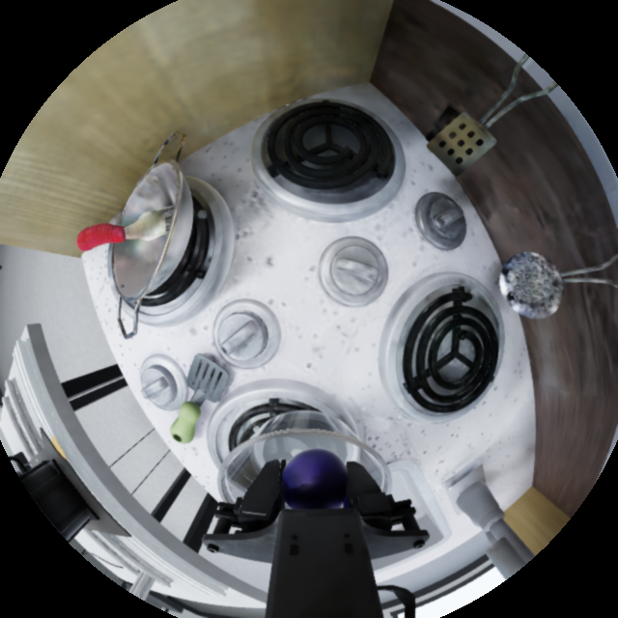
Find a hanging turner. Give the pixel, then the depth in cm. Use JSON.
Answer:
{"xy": [433, 147], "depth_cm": 10.9}

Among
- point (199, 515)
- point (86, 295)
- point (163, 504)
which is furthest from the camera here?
point (86, 295)

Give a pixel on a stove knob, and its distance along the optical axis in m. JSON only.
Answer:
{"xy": [244, 340], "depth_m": 0.152}

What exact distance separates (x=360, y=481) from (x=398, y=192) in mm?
210

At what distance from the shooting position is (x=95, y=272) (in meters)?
0.170

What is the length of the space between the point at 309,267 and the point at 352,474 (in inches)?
5.61

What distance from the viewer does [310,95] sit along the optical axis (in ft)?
0.540

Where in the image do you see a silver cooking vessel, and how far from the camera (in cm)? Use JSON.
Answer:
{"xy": [163, 254], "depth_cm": 9.8}

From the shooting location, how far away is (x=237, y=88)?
0.391 feet

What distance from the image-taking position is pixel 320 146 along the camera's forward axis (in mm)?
156

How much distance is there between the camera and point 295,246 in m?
0.171

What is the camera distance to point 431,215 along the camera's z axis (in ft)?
0.523

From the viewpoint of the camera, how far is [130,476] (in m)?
0.801

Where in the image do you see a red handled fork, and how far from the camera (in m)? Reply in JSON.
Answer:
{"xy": [150, 229], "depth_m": 0.135}

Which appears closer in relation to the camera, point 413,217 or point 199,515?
point 413,217

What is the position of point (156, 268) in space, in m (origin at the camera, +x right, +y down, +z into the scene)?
(-0.078, -0.021, 0.100)

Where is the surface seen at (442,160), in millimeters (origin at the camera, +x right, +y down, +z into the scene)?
(85, -95, 109)

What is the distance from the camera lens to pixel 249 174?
0.168 meters

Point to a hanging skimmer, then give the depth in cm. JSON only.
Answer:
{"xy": [524, 260], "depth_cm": 9.4}

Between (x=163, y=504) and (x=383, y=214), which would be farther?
(x=163, y=504)

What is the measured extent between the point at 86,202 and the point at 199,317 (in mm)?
161

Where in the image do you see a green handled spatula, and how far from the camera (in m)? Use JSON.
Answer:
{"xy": [177, 430], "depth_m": 0.154}
